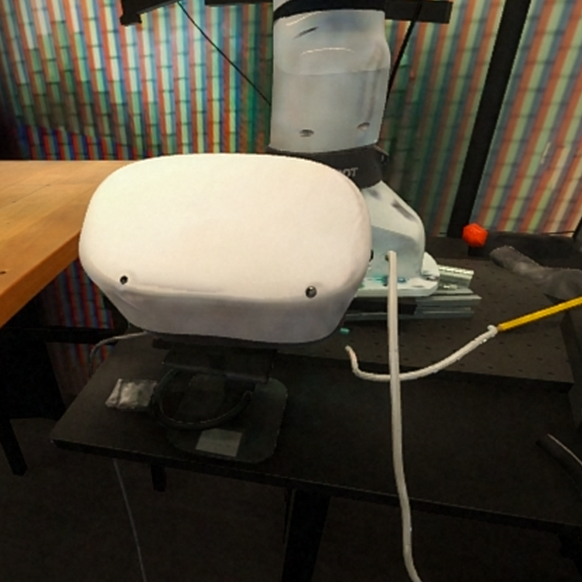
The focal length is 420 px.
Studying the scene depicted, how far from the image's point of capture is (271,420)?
355 mm

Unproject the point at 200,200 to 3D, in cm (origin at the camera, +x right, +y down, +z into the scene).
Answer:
(-5.1, -4.7, 23.3)

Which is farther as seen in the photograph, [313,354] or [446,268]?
[446,268]

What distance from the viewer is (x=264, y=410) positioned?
36.5 cm

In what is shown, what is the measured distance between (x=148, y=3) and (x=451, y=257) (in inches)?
27.62

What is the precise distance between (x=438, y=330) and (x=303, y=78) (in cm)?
29.6

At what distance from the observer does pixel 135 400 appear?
0.35 m

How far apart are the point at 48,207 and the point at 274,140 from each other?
287mm

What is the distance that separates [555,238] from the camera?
0.78m

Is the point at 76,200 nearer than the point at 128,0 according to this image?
Yes

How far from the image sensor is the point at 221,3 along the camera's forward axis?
0.80 meters

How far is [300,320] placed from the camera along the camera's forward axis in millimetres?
236

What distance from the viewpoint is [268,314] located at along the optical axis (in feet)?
0.74

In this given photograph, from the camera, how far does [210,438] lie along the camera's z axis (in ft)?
1.07

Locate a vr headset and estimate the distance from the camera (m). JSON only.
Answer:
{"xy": [206, 269], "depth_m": 0.219}

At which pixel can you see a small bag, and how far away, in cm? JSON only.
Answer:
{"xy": [143, 393], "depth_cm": 36.2}

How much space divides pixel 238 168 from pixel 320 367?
0.844 feet

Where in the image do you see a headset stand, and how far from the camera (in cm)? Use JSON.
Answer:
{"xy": [230, 372], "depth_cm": 26.6}

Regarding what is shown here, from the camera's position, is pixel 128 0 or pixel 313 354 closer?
pixel 313 354

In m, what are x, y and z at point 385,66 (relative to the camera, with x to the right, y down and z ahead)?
(0.078, -0.201, 0.460)
